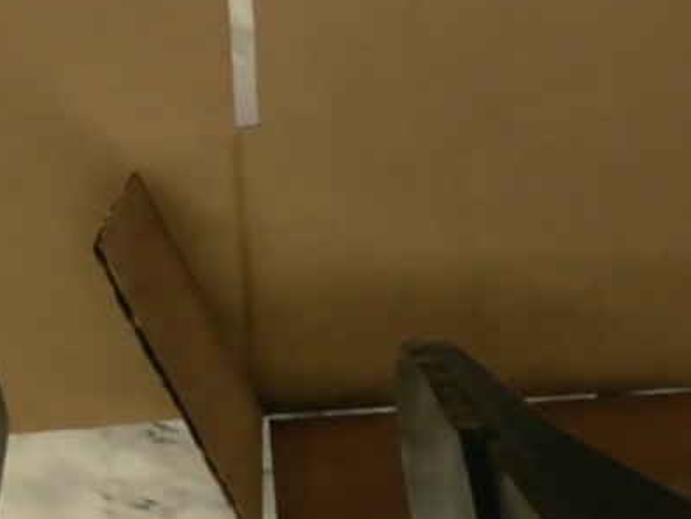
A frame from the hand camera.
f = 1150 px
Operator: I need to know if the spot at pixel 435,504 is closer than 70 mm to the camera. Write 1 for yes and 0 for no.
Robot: 0
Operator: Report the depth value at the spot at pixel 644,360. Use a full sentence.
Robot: The spot at pixel 644,360 appears at a camera distance of 241 mm.
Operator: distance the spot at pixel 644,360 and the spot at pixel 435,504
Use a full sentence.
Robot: The estimated distance from the spot at pixel 435,504 to the spot at pixel 644,360 is 123 mm.
